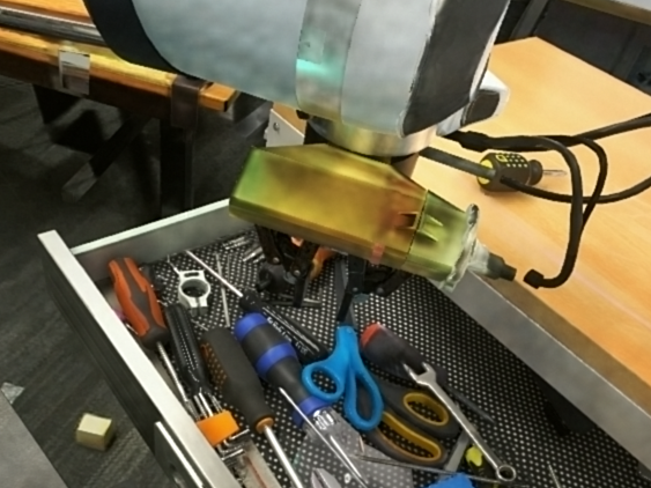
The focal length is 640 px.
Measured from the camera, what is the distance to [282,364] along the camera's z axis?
520 mm

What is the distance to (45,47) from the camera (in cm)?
102.2

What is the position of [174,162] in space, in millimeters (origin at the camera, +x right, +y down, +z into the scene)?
(-265, -136, 1113)

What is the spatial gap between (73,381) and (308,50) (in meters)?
1.329

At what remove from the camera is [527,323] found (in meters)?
0.514

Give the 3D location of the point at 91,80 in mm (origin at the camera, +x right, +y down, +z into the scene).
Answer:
(-379, -259, 1043)

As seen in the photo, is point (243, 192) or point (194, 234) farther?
point (194, 234)

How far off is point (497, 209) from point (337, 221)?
0.919 feet

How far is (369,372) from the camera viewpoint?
0.560 meters

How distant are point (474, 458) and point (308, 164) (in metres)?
0.283

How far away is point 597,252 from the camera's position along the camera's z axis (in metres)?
0.567

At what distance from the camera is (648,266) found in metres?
0.564

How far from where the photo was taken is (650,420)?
455 millimetres

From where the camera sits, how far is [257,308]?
58.5cm

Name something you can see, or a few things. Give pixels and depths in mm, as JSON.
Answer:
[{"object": "blue-handled scissors", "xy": [350, 368], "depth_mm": 542}]

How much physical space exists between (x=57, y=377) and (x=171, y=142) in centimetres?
65.9

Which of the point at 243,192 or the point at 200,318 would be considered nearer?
the point at 243,192
